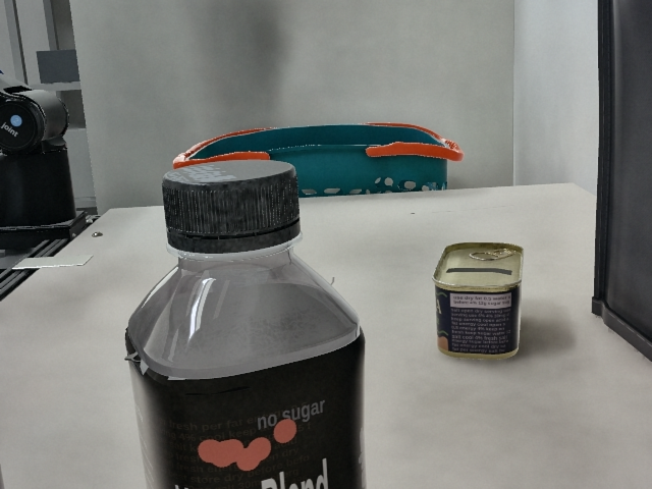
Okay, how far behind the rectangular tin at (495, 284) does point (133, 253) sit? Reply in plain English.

Point (133, 253) sits deeper in the scene than the rectangular tin at (495, 284), by 30.7 cm.

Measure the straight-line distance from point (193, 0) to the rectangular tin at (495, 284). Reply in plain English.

The estimated distance from the rectangular tin at (495, 284) to point (193, 0) is 92.4 cm.

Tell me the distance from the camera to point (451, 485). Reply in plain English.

Point (451, 485) lies at roughly 36.1 cm from the camera.

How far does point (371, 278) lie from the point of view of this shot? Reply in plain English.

The distance between the camera and point (371, 278) comes out to 67.0 cm.

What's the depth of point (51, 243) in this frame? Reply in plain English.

The image puts point (51, 243) at a depth of 86.9 cm.

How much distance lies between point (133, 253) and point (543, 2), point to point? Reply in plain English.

Measured point to point, point (133, 253) and point (543, 2) are 67.9 cm apart.

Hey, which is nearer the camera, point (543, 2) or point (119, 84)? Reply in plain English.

Of point (543, 2) and point (119, 84), the one in front from the camera's view is point (543, 2).

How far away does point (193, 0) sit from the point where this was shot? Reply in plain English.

The range from the camera to point (193, 0) is 125.1 cm.

